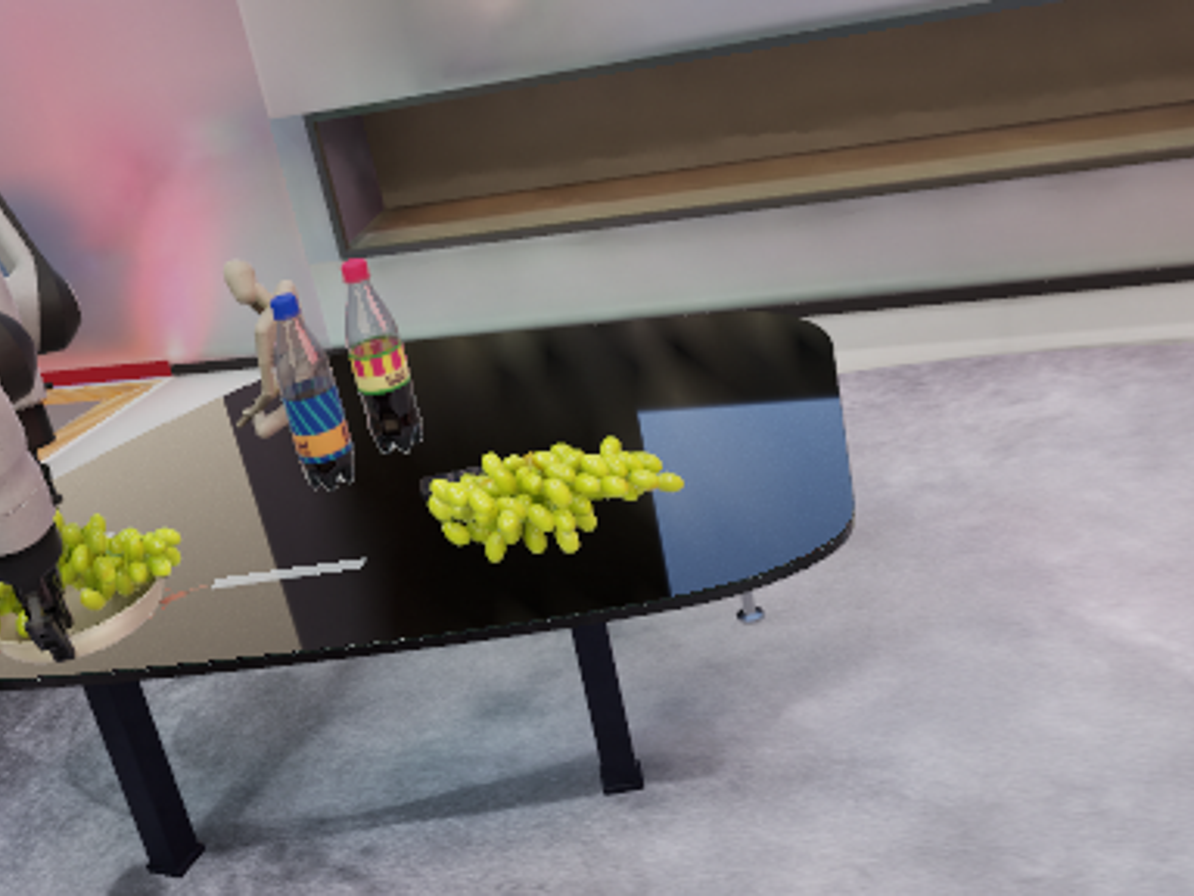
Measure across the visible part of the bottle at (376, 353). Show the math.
True size ≈ 21.4 cm
Edges: (357, 277), (401, 450)
Size in the image = sqrt((401 - 357)^2 + (450 - 277)^2) = 179 px
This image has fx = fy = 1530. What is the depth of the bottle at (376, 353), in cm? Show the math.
Distance = focal length * true size / size in the image = 1530 * 21.4 / 179 = 182.9 cm
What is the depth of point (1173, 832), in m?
1.508
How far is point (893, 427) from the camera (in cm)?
241.6
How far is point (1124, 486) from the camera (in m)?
2.102
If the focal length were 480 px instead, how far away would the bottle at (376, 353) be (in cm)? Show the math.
Distance = focal length * true size / size in the image = 480 * 21.4 / 179 = 57.4 cm
